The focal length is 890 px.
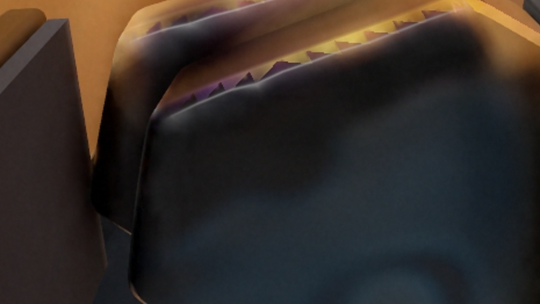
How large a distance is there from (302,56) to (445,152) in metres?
0.015

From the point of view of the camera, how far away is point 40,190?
0.254 feet

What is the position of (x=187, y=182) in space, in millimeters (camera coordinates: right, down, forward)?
(-7, 3, 76)

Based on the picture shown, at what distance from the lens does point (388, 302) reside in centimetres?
8.1

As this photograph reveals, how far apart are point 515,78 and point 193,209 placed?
0.029 metres

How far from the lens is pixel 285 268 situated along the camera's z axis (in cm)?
8.0

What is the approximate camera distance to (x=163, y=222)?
0.078 m

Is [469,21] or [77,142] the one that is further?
[77,142]

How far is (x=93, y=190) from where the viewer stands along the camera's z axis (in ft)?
0.305

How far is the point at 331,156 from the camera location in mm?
75

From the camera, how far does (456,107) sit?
0.073 meters

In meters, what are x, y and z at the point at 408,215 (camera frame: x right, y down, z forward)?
(0.012, 0.006, 0.077)

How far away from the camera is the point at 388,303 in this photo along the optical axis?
0.081 metres

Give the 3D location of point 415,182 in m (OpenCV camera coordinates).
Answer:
(0.012, 0.003, 0.076)

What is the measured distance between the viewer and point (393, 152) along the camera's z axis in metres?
0.075

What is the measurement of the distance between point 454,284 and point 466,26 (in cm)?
2.4

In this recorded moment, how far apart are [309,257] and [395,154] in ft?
0.040
